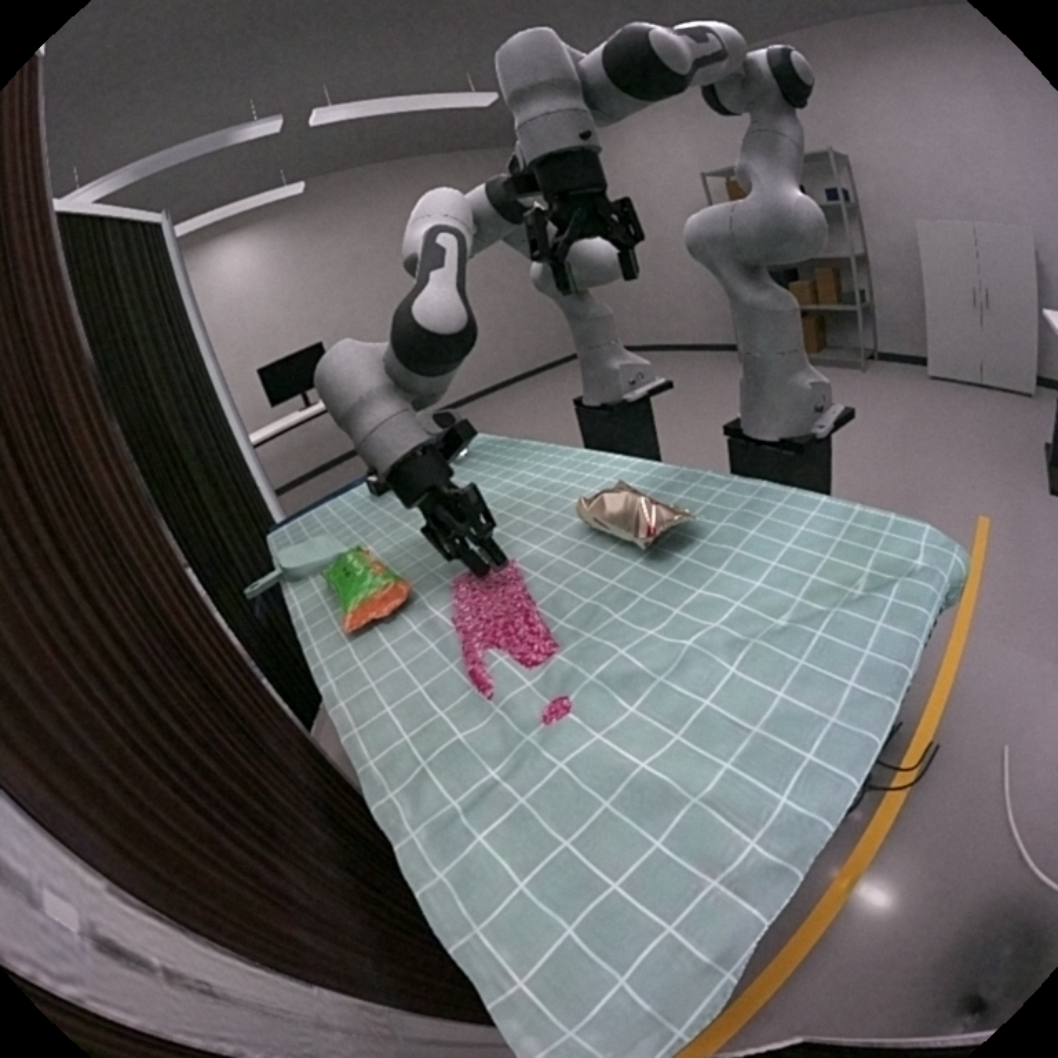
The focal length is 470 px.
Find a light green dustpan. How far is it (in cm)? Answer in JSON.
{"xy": [303, 555], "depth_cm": 78.4}
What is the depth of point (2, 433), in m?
0.20
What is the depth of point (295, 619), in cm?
64.1
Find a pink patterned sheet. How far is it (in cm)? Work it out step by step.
Location: (506, 628)
Opposite edges: (460, 640), (536, 609)
Apparent size = √((536 - 460)² + (640 - 609)²) = 82 px
True size ≈ 8.9 cm
Depth = focal length × true size / apparent size = 470 × 8.9 / 82 = 51.0 cm
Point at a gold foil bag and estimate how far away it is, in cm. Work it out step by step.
Location: (601, 510)
Opposite edges: (624, 538), (643, 494)
Apparent size = √((643 - 624)² + (538 - 494)²) = 48 px
True size ≈ 5.8 cm
Depth = focal length × true size / apparent size = 470 × 5.8 / 48 = 56.8 cm
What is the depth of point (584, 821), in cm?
28.4
